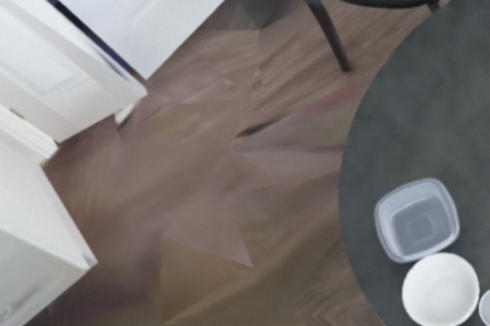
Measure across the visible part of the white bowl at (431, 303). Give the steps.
Physical size ≈ 16.0 cm
Opposite edges: (402, 291), (478, 291)
Apparent size = 478 - 402 = 76 px
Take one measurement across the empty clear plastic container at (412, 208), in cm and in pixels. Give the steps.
Physical size ≈ 18.0 cm
Opposite edges: (378, 235), (455, 205)
Apparent size = sqrt((455 - 378)^2 + (235 - 205)^2) = 83 px
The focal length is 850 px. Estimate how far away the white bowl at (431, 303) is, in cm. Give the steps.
Distance = focal length * physical size / apparent size = 850 * 16.0 / 76 = 178.9 cm
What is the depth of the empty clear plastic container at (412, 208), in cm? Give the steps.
Distance = focal length * physical size / apparent size = 850 * 18.0 / 83 = 184.3 cm
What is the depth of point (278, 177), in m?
2.988
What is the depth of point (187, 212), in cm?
308.4
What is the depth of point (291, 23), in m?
3.197
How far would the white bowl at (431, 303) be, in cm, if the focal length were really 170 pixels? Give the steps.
Distance = focal length * physical size / apparent size = 170 * 16.0 / 76 = 35.8 cm
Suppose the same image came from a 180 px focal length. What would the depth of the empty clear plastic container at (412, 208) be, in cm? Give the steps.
Distance = focal length * physical size / apparent size = 180 * 18.0 / 83 = 39.0 cm
